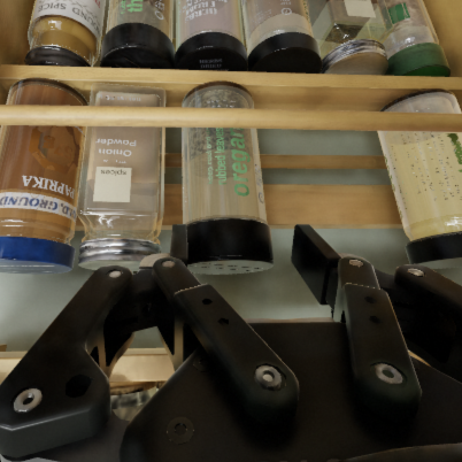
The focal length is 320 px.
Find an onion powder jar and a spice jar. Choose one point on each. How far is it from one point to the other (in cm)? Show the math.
Onion powder jar: pixel (137, 208), depth ≈ 16.6 cm
Spice jar: pixel (438, 192), depth ≈ 18.0 cm
Difference across the image ≈ 16.6 cm
Depth difference = 18.0 − 16.6 = 1.4 cm
Distance = √(difference across the image² + depth difference²) = √(16.6² + 1.4²) = 16.7 cm
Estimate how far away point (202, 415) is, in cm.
6.5
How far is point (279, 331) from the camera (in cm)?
8.8
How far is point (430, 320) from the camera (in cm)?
11.7
